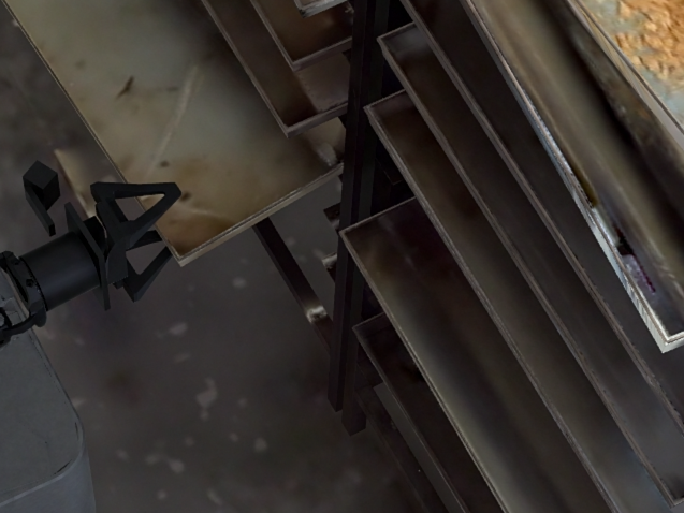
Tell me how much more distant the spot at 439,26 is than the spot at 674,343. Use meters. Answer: About 0.39 meters
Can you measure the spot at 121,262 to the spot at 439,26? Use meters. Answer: About 0.47 meters
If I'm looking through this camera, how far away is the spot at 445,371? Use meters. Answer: About 2.13 meters
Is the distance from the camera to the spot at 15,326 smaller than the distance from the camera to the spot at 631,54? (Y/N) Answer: N
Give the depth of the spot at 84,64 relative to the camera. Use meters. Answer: About 2.30 meters
